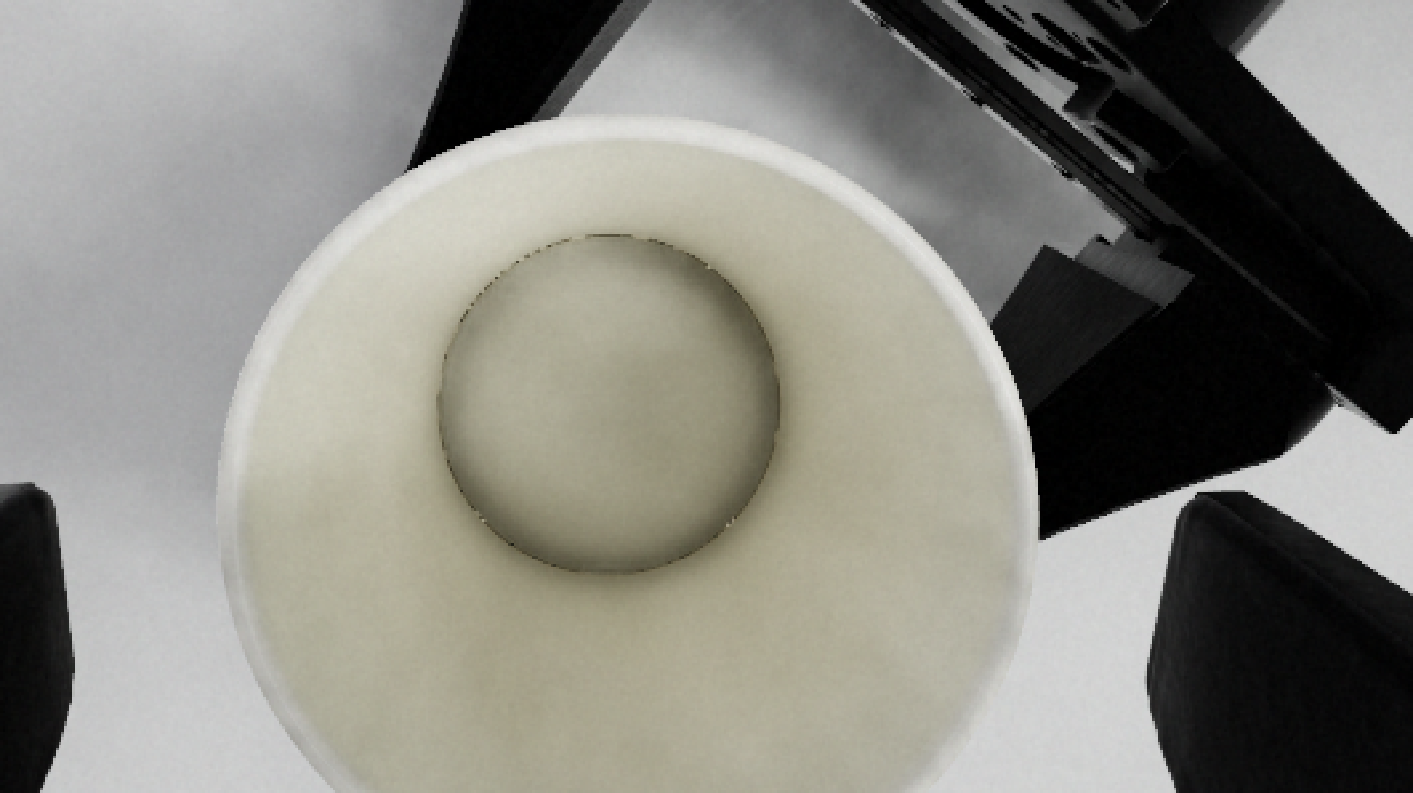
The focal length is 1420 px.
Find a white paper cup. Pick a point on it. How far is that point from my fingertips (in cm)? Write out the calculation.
Where the fingertips would meet: pixel (622, 570), depth ≈ 11.8 cm
White paper cup: pixel (624, 472), depth ≈ 20.8 cm
Ahead = object depth − fingertip depth = 20.8 − 11.8 = 9.0 cm
Right of the fingertips ≈ 0.0 cm
Down from the fingertips ≈ 0.6 cm
Total distance = √(ahead² + right² + down²) = √(9.0² + 0.0² + 0.6²) = 9.0 cm
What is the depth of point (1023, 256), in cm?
22.3
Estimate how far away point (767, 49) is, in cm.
22.0
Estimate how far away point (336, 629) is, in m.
0.149
